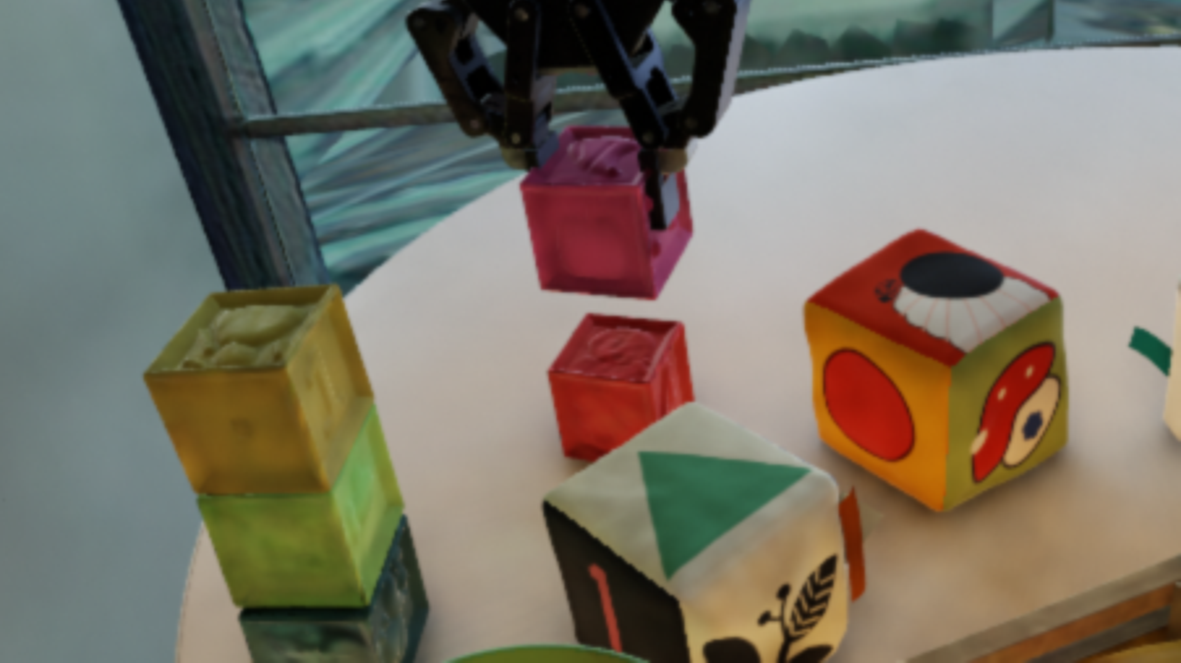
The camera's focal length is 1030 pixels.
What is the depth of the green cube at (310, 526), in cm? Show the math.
Physical span ≈ 7.6 cm
Opposite edges: (217, 560), (402, 493)
Span in pixels = √((402 - 217)² + (560 - 493)²) = 197 px
Distance from the camera = focal length × physical span / span in pixels = 1030 × 7.6 / 197 = 39.7 cm
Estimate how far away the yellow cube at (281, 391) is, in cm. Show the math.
Physical span ≈ 8.1 cm
Opposite edges: (154, 400), (370, 385)
Span in pixels = √((370 - 154)² + (400 - 385)²) = 217 px
Distance from the camera = focal length × physical span / span in pixels = 1030 × 8.1 / 217 = 38.4 cm
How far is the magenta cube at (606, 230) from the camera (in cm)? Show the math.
Physical span ≈ 7.7 cm
Opposite edges: (606, 125), (606, 296)
Span in pixels = 296 - 125 = 171 px
Distance from the camera = focal length × physical span / span in pixels = 1030 × 7.7 / 171 = 46.4 cm
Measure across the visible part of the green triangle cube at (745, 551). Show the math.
Physical span ≈ 11.9 cm
Opposite edges: (543, 498), (864, 582)
Span in pixels = √((864 - 543)² + (582 - 498)²) = 332 px
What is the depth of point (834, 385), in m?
0.461
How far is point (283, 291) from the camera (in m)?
0.381
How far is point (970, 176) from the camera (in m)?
0.699
